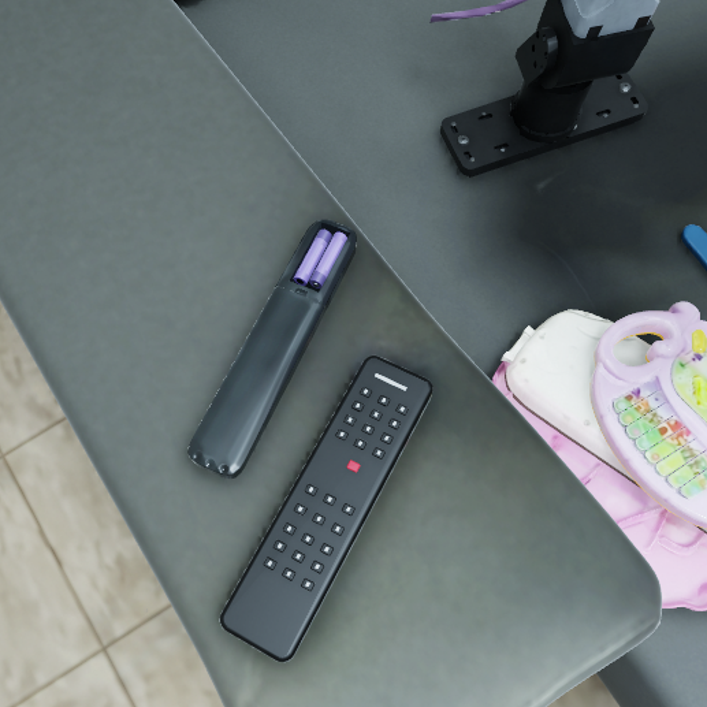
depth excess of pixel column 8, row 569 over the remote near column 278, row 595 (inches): 22.0
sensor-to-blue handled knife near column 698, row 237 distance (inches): 28.0
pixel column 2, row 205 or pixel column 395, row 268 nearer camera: pixel column 2, row 205
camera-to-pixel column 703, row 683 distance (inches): 21.4
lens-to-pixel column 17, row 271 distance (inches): 19.8
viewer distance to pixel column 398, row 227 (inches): 28.3
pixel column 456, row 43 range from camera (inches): 32.4
